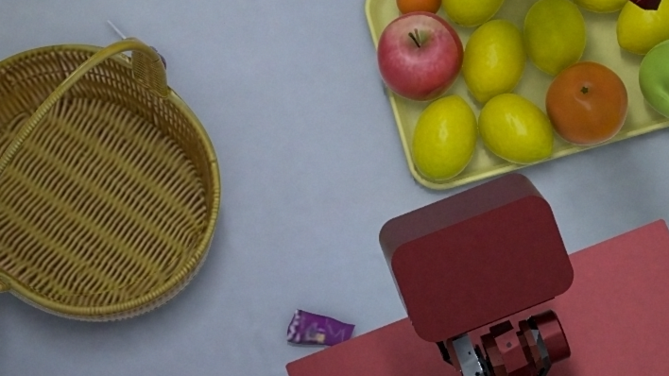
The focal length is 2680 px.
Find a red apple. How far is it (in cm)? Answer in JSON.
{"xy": [426, 60], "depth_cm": 247.4}
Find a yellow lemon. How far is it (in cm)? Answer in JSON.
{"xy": [511, 115], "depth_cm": 246.1}
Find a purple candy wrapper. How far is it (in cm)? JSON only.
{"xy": [311, 331], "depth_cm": 245.2}
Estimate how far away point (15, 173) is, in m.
2.521
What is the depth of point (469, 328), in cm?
169.7
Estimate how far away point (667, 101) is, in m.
2.466
